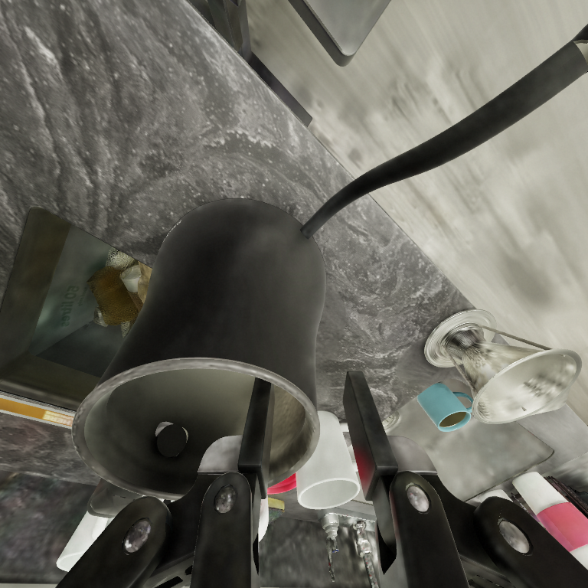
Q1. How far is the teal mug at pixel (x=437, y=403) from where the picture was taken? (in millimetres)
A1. 504

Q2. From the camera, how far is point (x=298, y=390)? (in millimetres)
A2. 64

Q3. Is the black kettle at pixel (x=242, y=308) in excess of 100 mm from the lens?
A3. no

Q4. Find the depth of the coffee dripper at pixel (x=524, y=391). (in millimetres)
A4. 237

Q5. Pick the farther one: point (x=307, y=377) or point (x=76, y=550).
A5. point (x=76, y=550)

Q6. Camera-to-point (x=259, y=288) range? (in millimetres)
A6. 90

